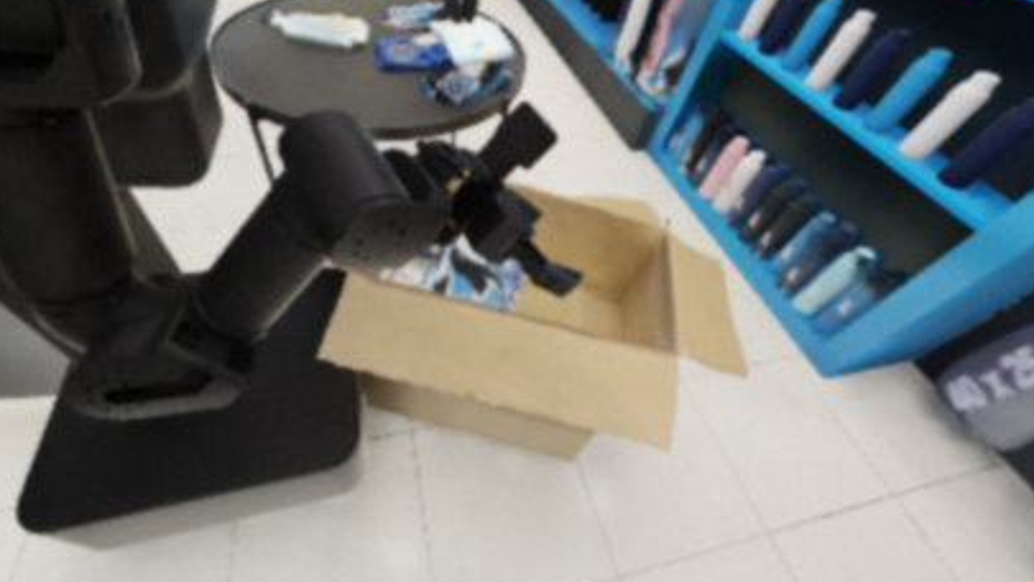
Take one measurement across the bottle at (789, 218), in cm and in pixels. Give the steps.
Actual size: about 30.0 cm
Edges: (755, 257), (809, 196)
Size in pixels = sqrt((809 - 755)^2 + (257 - 196)^2) = 81 px
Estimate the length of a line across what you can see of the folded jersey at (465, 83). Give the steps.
Actual size: about 21.9 cm
Edges: (421, 88), (510, 80)
Size in pixels = sqrt((510 - 421)^2 + (88 - 80)^2) = 89 px
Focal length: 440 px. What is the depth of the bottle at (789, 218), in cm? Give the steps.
Distance from the camera = focal length * actual size / size in pixels = 440 * 30.0 / 81 = 163.0 cm
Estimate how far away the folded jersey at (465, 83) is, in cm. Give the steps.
Distance from the camera = focal length * actual size / size in pixels = 440 * 21.9 / 89 = 108.3 cm
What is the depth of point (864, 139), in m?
1.327
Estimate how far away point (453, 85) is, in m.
1.011
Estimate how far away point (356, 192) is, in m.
0.310
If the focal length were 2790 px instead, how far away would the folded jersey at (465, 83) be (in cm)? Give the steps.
Distance from the camera = focal length * actual size / size in pixels = 2790 * 21.9 / 89 = 686.5 cm
